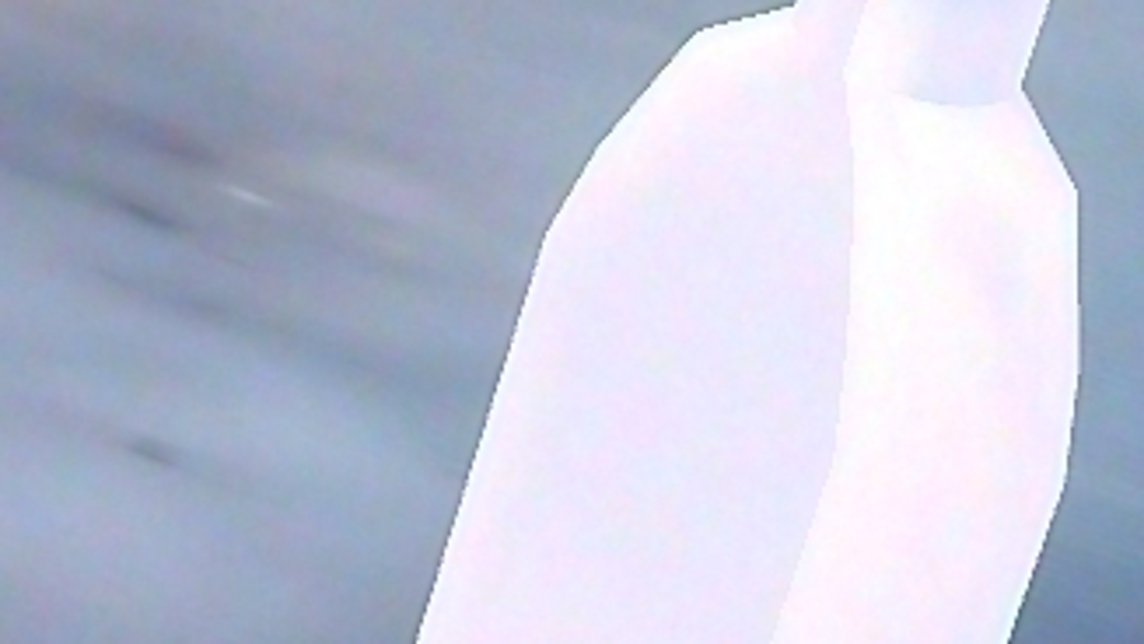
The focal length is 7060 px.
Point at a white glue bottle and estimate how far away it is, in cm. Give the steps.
Pixel: (876, 344)
Edges: (521, 317), (1053, 507)
Apparent size = √((1053 - 521)² + (507 - 317)²) = 565 px
Actual size ≈ 4.1 cm
Depth = focal length × actual size / apparent size = 7060 × 4.1 / 565 = 51.2 cm
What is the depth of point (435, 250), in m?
0.614
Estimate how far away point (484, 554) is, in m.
0.510
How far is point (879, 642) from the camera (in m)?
0.490
